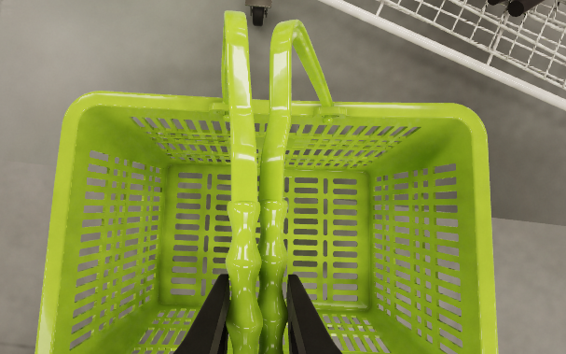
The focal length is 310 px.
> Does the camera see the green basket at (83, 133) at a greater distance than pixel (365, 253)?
Nope.
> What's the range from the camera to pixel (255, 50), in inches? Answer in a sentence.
Pixel (255, 50) appears at a camera distance of 21.0 in.
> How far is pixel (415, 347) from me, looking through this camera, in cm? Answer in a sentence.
Pixel (415, 347) lies at roughly 33.2 cm from the camera.
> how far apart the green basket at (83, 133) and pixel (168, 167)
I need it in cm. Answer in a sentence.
A string stretched from the green basket at (83, 133) to pixel (168, 167) would measure 17.1 cm.
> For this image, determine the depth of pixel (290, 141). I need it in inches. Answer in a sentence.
From where the picture was taken, pixel (290, 141) is about 12.6 in away.
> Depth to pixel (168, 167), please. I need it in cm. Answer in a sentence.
Measured from the camera, pixel (168, 167) is 42.0 cm away.
